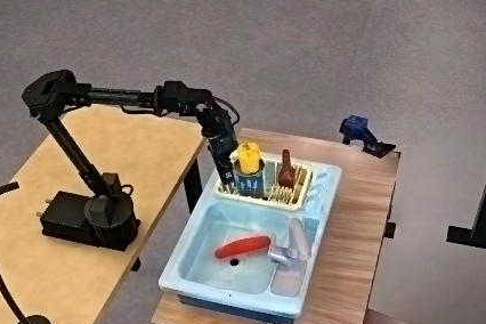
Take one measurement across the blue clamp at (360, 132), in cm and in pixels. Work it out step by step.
Real span ≈ 14.3 cm
Edges: (341, 125), (395, 147)
Apparent span = √((395 - 341)² + (147 - 125)²) = 58 px
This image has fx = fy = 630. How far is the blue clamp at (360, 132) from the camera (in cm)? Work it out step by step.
Depth = focal length × real span / apparent span = 630 × 14.3 / 58 = 155.3 cm
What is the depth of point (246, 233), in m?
1.313
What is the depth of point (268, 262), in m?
1.263
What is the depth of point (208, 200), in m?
1.298
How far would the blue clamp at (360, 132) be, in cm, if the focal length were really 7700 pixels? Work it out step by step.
Depth = focal length × real span / apparent span = 7700 × 14.3 / 58 = 1898.4 cm
